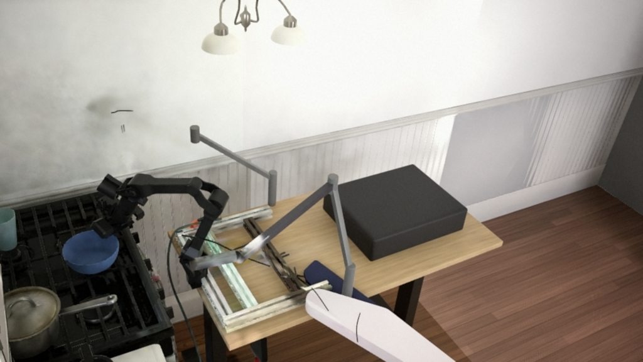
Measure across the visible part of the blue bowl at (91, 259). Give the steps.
Real size ≈ 17.3 cm
Opposite edges: (62, 252), (117, 252)
Apparent size = 117 - 62 = 55 px
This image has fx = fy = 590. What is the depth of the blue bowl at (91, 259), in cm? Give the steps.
Depth = focal length × real size / apparent size = 590 × 17.3 / 55 = 185.6 cm
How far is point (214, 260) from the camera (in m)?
1.49
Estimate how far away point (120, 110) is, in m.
2.16
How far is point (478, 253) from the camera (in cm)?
226.3
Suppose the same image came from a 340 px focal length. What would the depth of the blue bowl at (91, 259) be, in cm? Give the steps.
Depth = focal length × real size / apparent size = 340 × 17.3 / 55 = 106.9 cm
